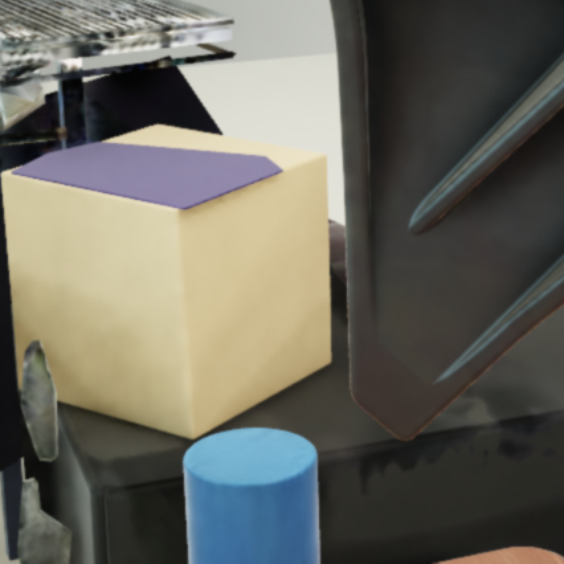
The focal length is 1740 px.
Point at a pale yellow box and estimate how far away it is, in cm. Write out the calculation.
Position in the image: (144, 306)
Endpoints: (10, 286), (329, 278)
Size in the image = √((329 − 10)² + (286 − 278)²) = 319 px
Physical size ≈ 26.0 cm
Distance = focal length × physical size / size in the image = 1740 × 26.0 / 319 = 141.8 cm
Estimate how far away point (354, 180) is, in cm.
26.2
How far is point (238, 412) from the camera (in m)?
1.381
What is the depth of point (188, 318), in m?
1.308
